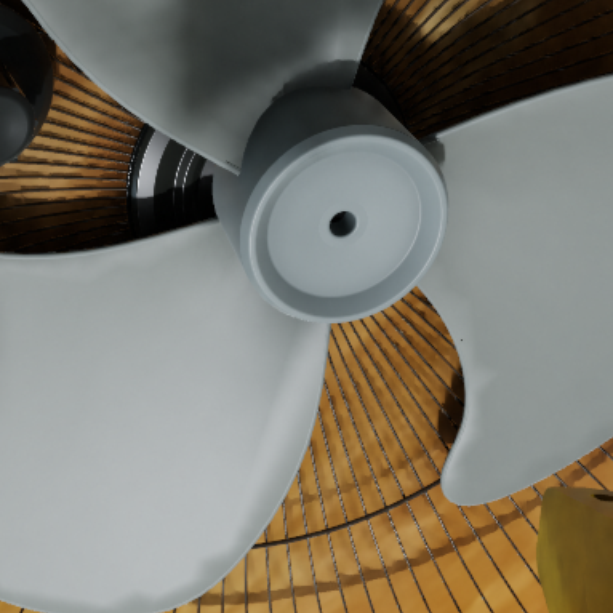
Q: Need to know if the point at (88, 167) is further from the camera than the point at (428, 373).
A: no
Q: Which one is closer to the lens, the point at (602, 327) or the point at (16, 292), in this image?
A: the point at (16, 292)
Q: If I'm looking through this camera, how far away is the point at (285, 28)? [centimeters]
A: around 35.4 cm
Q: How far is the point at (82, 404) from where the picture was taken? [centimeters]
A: around 39.6 cm
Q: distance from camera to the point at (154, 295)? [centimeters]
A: around 38.8 cm
